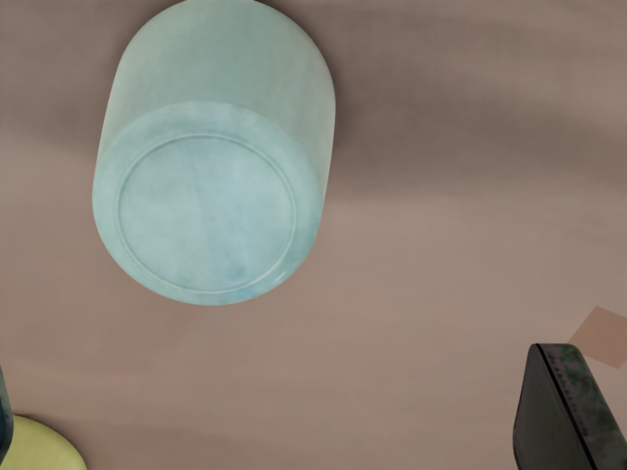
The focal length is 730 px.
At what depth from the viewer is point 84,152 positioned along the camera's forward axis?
0.855 feet

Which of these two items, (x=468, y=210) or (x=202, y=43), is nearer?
(x=202, y=43)

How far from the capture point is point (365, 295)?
0.295 meters

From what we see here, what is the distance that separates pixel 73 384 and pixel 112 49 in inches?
5.69

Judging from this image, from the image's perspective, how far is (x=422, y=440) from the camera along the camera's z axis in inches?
13.14

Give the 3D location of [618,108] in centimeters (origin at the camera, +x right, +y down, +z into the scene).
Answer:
(10.9, -4.5, 26.3)

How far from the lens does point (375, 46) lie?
0.813 ft

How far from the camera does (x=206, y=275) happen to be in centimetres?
19.0

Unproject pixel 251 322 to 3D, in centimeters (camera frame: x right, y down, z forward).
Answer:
(-2.5, 3.5, 29.8)

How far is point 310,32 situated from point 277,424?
0.565 ft

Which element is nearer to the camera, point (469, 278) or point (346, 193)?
point (346, 193)

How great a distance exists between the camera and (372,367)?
312mm

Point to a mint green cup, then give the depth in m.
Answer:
(258,96), 0.181 m

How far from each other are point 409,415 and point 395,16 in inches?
6.87

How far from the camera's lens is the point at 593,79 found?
0.257 meters

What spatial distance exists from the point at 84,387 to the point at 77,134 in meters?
0.113

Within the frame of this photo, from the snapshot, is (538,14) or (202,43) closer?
(202,43)

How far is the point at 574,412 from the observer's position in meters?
0.099
